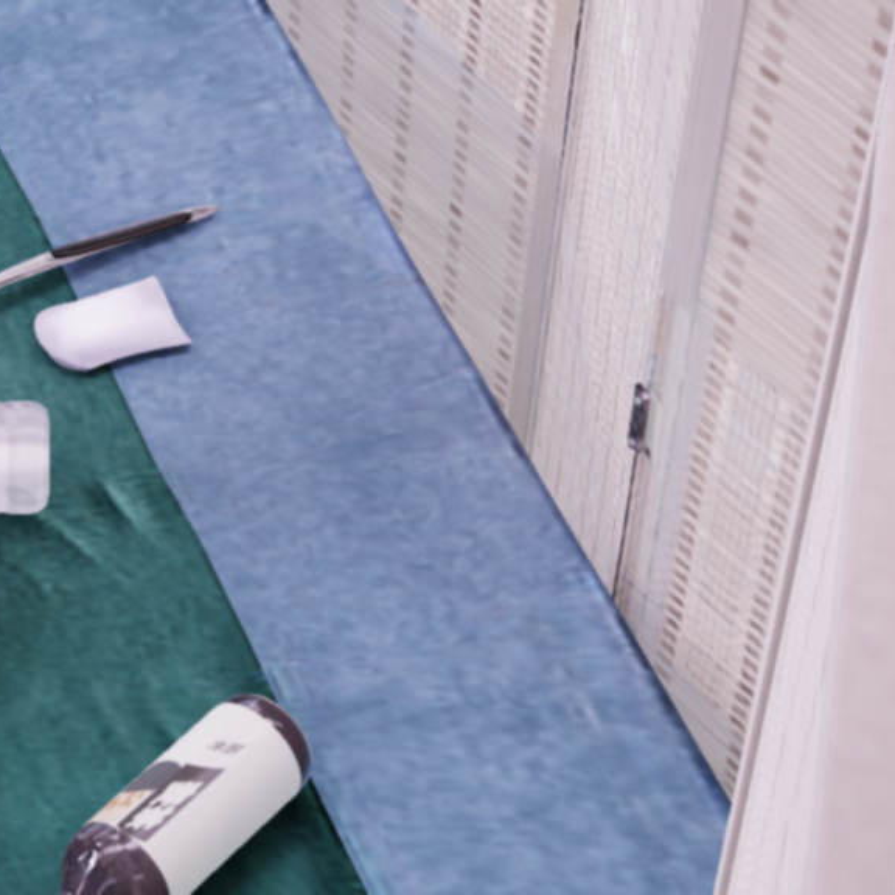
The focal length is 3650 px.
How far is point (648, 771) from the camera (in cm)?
205.8
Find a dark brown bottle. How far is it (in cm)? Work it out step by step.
Position in the image: (185, 790)
Opposite edges: (145, 770), (225, 860)
Size in pixels = sqrt((225 - 145)**2 + (860 - 770)**2) = 120 px
Actual size ~ 6.5 cm
Depth = focal length * actual size / size in pixels = 3650 * 6.5 / 120 = 197.7 cm
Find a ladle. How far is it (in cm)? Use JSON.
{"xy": [153, 224], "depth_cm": 235.9}
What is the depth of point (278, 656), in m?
2.11
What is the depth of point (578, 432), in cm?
244.8
